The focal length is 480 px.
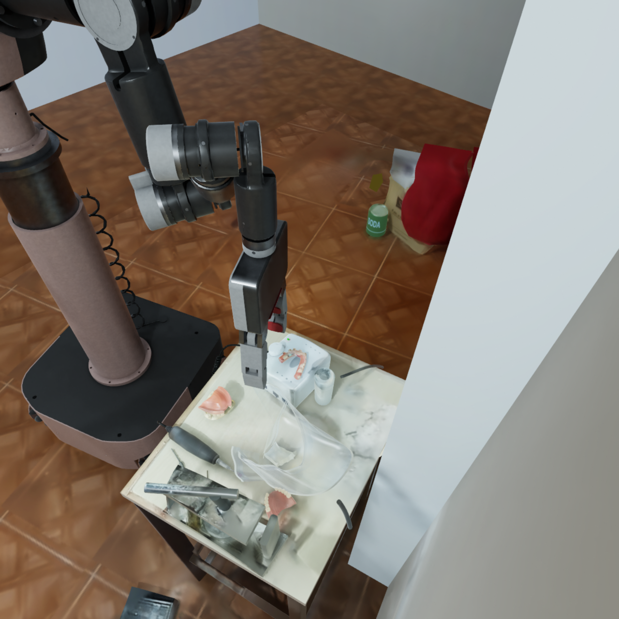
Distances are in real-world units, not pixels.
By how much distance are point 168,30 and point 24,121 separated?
0.441m

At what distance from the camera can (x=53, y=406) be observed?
4.632ft

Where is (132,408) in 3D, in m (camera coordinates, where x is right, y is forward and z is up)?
(-0.521, 1.411, -0.293)

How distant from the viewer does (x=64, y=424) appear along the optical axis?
137.5 cm

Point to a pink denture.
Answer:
(285, 498)

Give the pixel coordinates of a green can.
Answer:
[375, 211]

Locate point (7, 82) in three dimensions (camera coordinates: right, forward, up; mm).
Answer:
(-492, 780, 369)

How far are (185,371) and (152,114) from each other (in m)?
0.992

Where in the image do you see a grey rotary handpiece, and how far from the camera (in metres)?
(192, 441), 0.892 metres

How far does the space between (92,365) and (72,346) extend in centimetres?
12.0

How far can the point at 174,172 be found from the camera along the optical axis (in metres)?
0.524

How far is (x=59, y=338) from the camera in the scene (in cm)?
157.2

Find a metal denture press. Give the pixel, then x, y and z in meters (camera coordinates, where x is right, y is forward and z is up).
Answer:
[193, 506], at (-0.176, 0.723, -0.297)

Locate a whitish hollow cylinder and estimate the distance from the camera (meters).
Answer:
(324, 378), 0.949 meters

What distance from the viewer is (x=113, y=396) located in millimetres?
1436

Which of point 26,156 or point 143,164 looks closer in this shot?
point 143,164

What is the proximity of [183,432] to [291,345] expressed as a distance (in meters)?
0.270

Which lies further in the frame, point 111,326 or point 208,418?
point 111,326

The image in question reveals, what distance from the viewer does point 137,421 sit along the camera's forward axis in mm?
1384

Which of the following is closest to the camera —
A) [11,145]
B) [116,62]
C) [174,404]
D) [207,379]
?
[116,62]

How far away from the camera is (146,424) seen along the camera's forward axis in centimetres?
137.9

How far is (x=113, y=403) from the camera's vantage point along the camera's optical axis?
142.2cm
